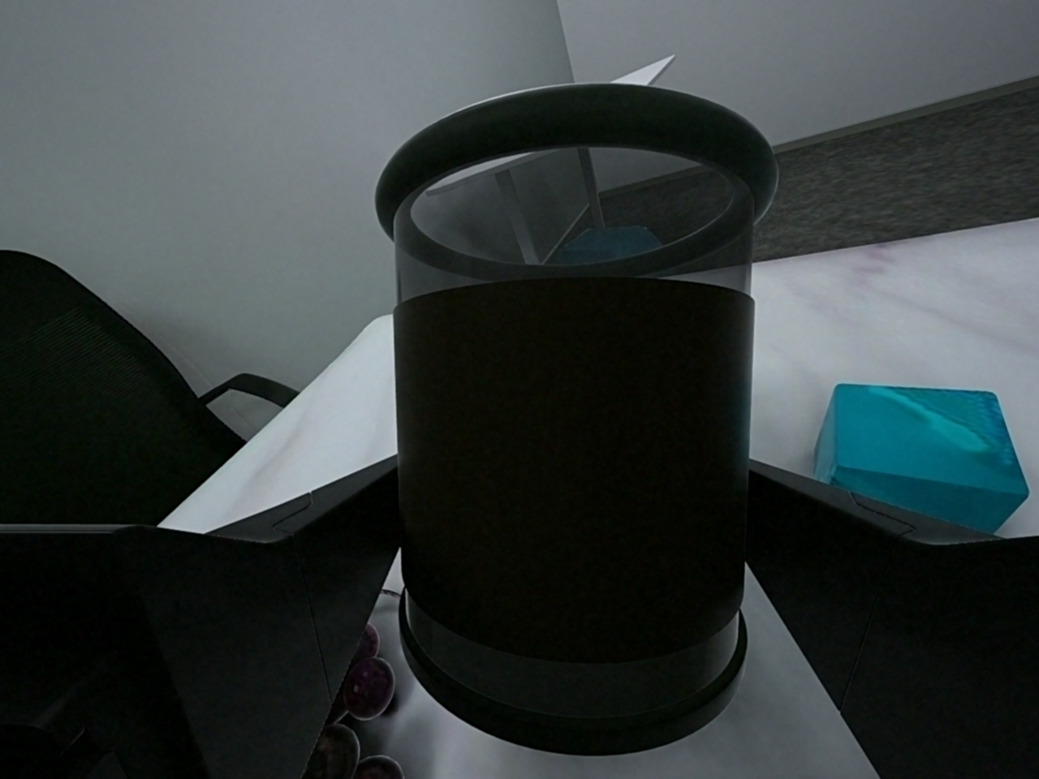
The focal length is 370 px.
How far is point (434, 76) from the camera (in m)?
1.472
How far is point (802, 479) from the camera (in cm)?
8.0
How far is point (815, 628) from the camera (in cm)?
7.0
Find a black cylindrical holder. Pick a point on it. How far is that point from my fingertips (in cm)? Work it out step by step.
Where the fingertips would meet: pixel (557, 468), depth: about 10.9 cm
Black cylindrical holder: pixel (522, 273), depth: about 5.6 cm
Forward = object depth - fingertip depth = 5.6 - 10.9 = -5.3 cm
Right of the fingertips: about -1.1 cm
Down from the fingertips: about -4.1 cm
Total distance = sqrt(forward^2 + right^2 + down^2) = sqrt((-5.3)^2 + (-1.1)^2 + (-4.1)^2) = 6.8 cm
